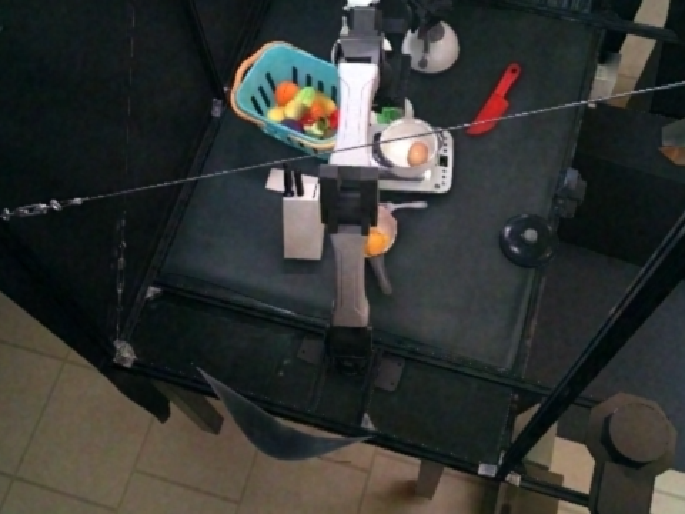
How much is the distance from the teal basket at 280,66 to point 26,327 (meters)? Just the number. 1.23
Who is nearer to the camera, point 26,327 or point 263,29? point 263,29
How far is the red knife at 495,109 from me, looking through this camera (meters)? Just the number. 1.78
Depth of point 417,294 from the viewer (meters)? Just the number. 1.63
Point 59,169 from the red knife at 495,109, distance (meters)? Just the number. 0.94
Does the teal basket at 280,66 sit beyond the 1 meter mark from the camera? Reply YES or NO. YES
Is the distance from the camera to point 223,183 smaller than the distance from the camera to point 59,169? Reply YES or NO. NO
